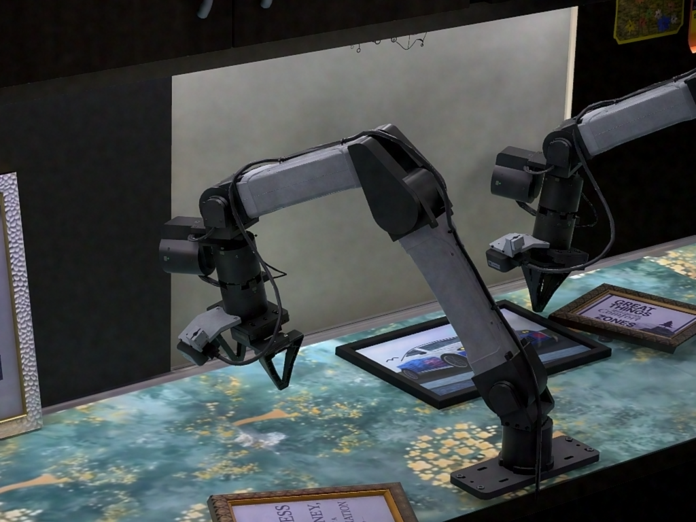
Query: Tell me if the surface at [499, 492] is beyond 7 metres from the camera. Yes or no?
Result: No
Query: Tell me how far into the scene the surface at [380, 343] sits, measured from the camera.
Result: 3.31 metres
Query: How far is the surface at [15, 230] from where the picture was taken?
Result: 2.96 metres
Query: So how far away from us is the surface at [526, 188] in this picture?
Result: 3.37 metres
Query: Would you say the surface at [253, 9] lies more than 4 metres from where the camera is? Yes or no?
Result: No
